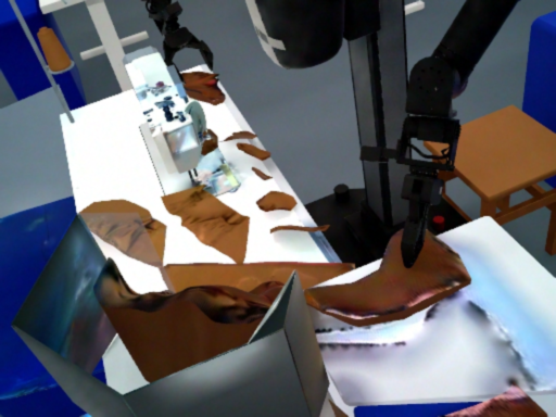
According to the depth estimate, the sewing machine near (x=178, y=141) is 1.37 meters from the camera.
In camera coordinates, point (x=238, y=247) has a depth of 1.32 meters.
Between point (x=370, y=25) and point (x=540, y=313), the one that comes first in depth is point (x=540, y=313).
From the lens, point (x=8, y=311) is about 1.44 meters away.
